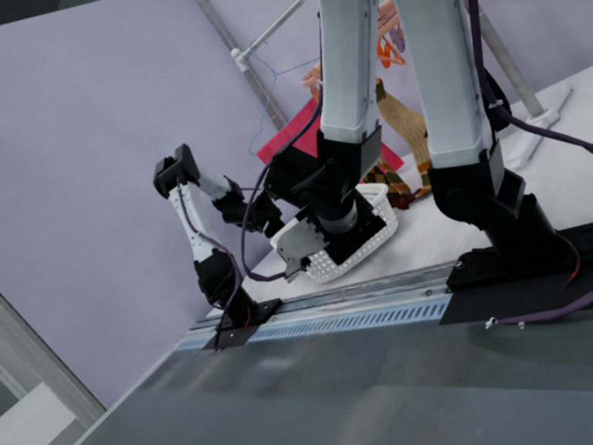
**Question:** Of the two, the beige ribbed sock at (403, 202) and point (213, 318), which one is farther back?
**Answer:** point (213, 318)

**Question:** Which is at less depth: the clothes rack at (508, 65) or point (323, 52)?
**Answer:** point (323, 52)

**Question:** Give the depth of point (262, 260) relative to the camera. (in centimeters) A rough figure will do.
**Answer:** 135 cm

